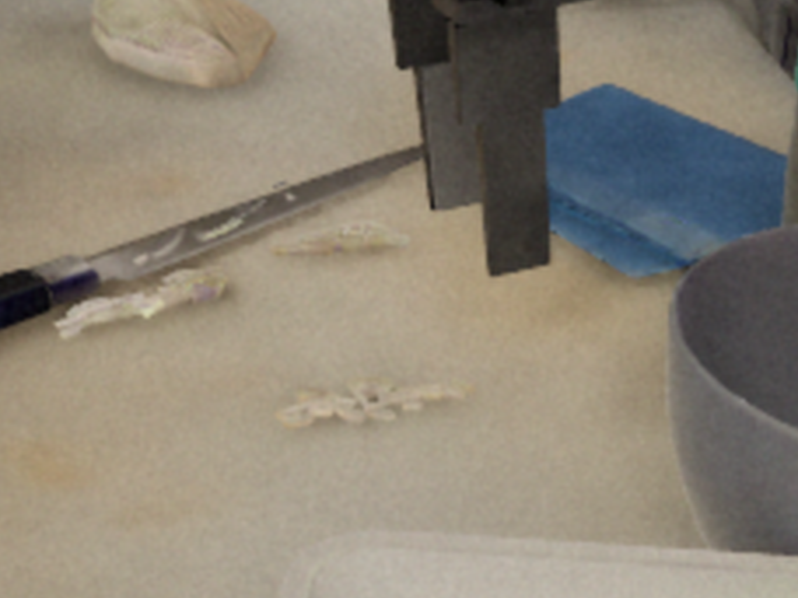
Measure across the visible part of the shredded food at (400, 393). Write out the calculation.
Actual span ≈ 6.4 cm
Edge pixels: (297, 404), (471, 387)
Apparent span = √((471 - 297)² + (404 - 387)²) = 175 px
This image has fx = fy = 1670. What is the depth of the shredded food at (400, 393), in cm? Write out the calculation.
Depth = focal length · actual span / apparent span = 1670 · 6.4 / 175 = 61.1 cm
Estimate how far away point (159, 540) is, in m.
0.525
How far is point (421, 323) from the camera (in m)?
0.636
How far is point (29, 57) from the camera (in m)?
0.875
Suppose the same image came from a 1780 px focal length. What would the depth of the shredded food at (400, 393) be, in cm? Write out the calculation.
Depth = focal length · actual span / apparent span = 1780 · 6.4 / 175 = 65.1 cm
